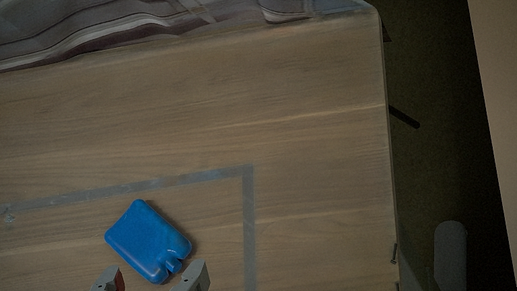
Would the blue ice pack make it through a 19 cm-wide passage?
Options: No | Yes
Yes
